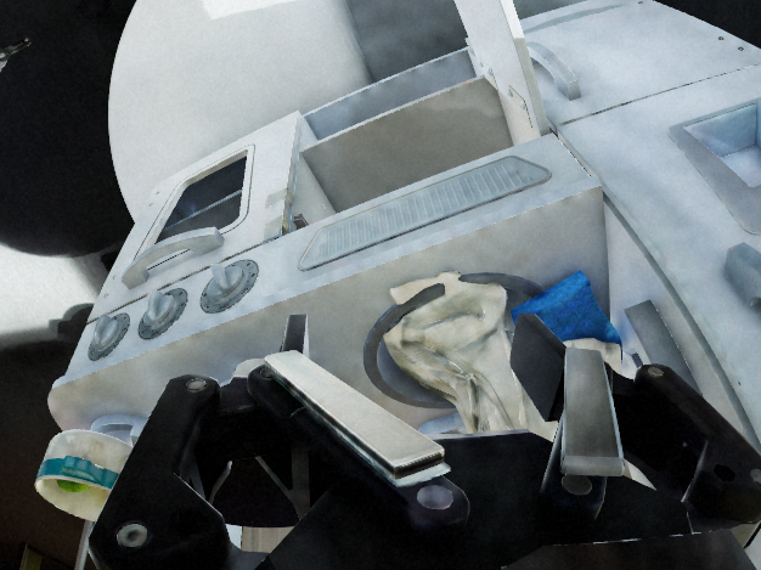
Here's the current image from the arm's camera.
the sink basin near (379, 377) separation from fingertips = 0.222 m
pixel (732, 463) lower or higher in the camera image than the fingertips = lower
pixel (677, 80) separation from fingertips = 0.347 m
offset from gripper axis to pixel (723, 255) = 0.177 m right and 0.024 m up
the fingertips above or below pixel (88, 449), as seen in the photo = above
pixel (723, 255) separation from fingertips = 0.180 m
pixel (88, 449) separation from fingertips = 0.359 m
